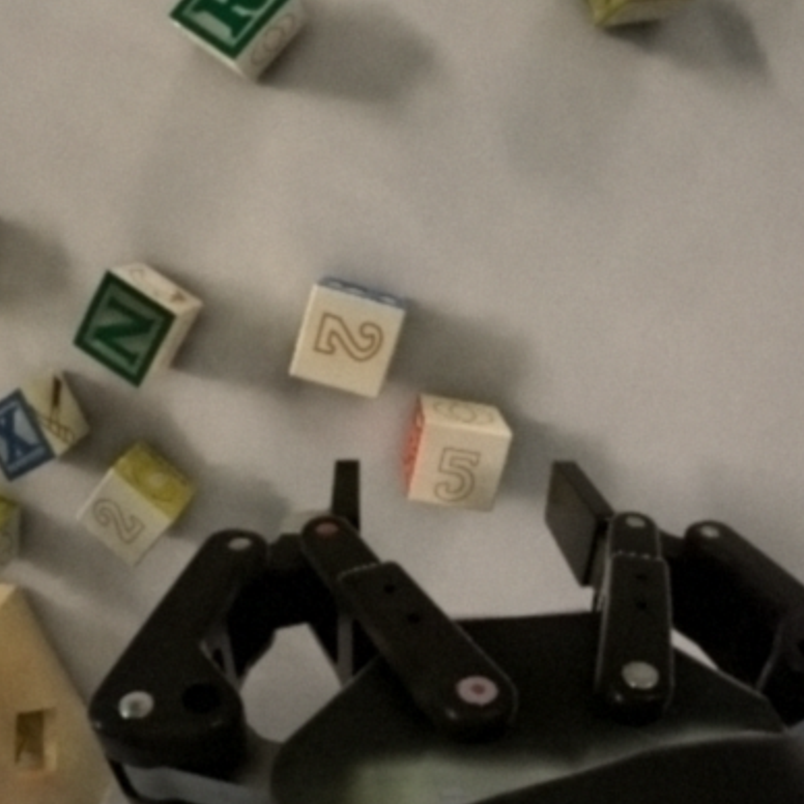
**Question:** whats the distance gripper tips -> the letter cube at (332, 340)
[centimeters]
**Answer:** about 5.8 cm

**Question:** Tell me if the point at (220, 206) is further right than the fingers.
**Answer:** no

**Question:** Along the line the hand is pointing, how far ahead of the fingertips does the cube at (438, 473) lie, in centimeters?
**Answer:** about 1.7 cm

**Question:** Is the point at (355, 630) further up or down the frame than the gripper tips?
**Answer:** down

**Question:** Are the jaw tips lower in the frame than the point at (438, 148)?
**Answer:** yes

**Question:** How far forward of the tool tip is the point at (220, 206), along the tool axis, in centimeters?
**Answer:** about 5.1 cm

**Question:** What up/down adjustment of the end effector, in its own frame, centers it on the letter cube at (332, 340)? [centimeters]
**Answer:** up: 4.1 cm

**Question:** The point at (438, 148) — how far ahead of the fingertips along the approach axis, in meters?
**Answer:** about 0.049 m

